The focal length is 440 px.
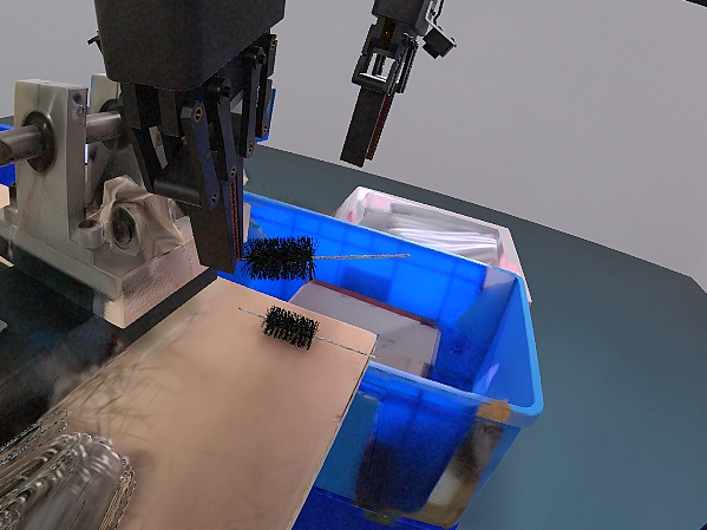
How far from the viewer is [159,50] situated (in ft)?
0.368

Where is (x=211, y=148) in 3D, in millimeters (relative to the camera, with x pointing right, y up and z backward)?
(-70, 57, -201)

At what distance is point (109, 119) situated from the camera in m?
0.250

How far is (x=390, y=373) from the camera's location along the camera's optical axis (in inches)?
18.75

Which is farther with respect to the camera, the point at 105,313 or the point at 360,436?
the point at 360,436

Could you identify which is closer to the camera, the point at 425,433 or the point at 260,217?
the point at 425,433

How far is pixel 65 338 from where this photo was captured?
218mm

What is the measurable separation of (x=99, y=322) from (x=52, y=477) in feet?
0.369

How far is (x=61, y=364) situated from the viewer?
0.218m

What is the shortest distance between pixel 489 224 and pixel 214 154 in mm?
1237

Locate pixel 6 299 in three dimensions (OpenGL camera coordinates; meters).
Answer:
(-0.231, -0.027, -0.226)

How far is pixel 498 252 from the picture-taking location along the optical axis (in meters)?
1.204

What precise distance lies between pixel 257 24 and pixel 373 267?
740mm

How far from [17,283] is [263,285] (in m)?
0.735

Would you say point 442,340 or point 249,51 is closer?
point 249,51

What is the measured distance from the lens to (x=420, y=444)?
517 mm

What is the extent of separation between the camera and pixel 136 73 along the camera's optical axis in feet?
0.394
